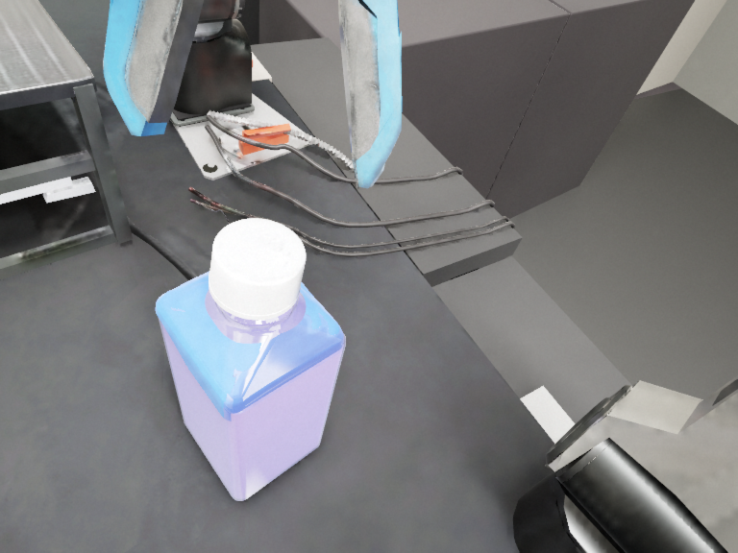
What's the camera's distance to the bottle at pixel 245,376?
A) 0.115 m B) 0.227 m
B
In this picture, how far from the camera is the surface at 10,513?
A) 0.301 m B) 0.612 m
A
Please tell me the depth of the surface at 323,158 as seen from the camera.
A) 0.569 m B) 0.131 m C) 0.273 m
A
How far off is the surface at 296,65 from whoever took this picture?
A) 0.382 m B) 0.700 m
B
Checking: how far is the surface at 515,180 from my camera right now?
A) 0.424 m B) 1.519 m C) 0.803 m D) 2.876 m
B
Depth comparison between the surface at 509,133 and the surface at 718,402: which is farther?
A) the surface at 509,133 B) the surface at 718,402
A
